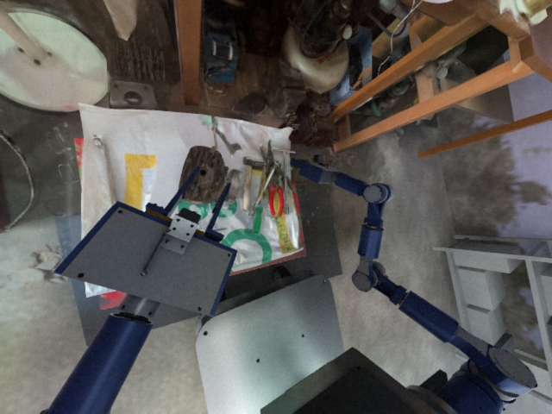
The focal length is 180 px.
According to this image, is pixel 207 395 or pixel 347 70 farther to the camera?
pixel 347 70

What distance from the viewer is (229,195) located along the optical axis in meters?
0.544

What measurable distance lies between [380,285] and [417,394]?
0.808ft

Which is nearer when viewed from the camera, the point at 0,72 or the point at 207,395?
the point at 207,395

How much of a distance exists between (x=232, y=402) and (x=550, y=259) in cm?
191.6

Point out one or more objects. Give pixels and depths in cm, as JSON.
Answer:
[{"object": "blue electric motor", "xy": [224, 57], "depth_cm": 62.1}]

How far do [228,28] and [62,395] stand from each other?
0.892 metres

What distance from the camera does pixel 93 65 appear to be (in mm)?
746

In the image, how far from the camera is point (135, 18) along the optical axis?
1.151 ft

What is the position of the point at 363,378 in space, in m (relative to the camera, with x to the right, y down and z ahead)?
(0.199, 0.388, 0.411)

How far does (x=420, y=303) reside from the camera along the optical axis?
49.8 cm

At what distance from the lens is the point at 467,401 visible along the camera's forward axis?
37.6cm

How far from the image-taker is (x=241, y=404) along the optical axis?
566 millimetres

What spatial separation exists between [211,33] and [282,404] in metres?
1.054

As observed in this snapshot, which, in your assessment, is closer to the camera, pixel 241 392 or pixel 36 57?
pixel 241 392

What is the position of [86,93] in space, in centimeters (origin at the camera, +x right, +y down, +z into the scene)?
(-76.7, -46.0, 73.5)

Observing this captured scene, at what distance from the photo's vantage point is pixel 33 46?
24.20 inches

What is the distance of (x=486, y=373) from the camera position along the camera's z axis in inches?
16.00
